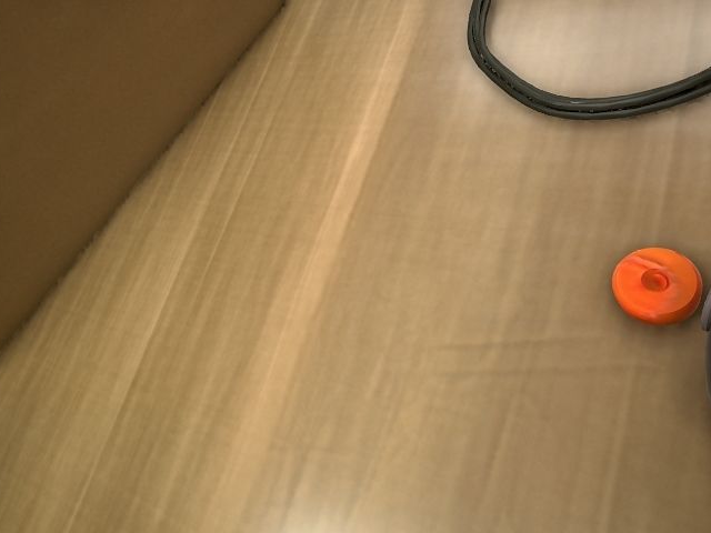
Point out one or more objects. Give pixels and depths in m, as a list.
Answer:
- orange disc [641, 290]: 0.279 m
- black cable coil [592, 110]: 0.339 m

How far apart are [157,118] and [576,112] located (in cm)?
35.4

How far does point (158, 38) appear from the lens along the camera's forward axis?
0.48m

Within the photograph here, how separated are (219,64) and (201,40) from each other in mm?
29

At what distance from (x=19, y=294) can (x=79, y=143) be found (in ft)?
0.48

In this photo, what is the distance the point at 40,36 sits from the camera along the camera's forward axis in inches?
16.45

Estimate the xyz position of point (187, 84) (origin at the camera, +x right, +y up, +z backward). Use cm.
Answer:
(-15.1, 16.4, -51.8)

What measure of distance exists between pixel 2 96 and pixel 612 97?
417 millimetres

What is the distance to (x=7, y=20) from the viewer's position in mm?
399

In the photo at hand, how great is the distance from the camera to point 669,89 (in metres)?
0.32

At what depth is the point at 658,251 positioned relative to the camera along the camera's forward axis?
28.3 centimetres

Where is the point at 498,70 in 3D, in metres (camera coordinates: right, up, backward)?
(0.095, 0.130, -0.382)

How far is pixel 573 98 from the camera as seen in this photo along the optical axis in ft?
1.14

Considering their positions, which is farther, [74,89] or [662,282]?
[74,89]

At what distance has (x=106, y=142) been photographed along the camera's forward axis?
0.49 m

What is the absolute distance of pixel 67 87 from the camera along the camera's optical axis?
17.63 inches

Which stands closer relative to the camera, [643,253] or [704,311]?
[704,311]

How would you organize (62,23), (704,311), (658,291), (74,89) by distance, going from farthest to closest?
(74,89) > (62,23) > (658,291) > (704,311)
